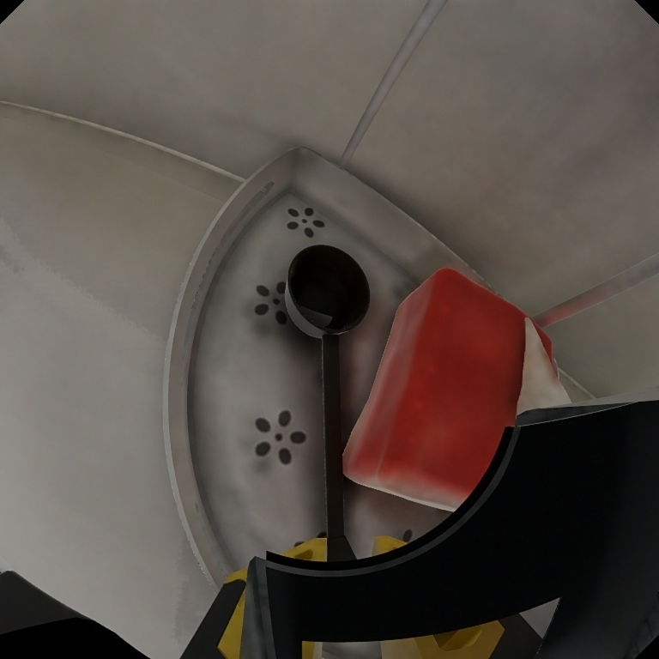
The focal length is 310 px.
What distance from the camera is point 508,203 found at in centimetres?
14.1

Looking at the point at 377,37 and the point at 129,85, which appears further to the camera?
the point at 129,85

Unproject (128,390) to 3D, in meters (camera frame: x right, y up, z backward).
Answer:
(-0.102, -0.031, -0.132)

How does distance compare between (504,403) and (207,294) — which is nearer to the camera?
(504,403)

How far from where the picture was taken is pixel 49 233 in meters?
0.136

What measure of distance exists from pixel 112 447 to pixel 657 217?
1.027 ft

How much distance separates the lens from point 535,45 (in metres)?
0.066

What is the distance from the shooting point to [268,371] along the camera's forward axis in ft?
0.466

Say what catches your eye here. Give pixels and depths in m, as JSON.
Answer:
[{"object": "black long scoop", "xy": [308, 284], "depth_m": 0.165}]

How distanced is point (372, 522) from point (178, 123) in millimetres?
270

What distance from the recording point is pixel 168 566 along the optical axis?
0.107 m

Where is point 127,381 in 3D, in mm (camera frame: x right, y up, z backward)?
(-103, -26, -133)

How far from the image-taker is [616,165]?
0.290 ft

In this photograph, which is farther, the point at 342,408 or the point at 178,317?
the point at 342,408

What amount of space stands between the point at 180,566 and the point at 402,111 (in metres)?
0.249

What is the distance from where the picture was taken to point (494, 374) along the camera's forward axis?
0.409 ft

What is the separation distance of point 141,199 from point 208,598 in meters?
0.240

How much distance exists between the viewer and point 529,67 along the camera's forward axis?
76mm
